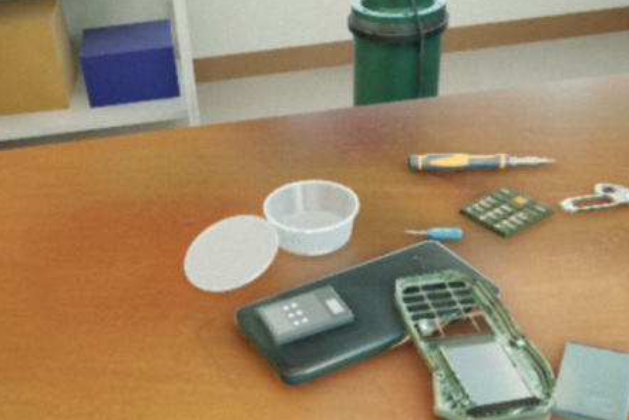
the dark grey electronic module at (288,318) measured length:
54 millimetres
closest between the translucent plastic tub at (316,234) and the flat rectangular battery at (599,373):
The flat rectangular battery
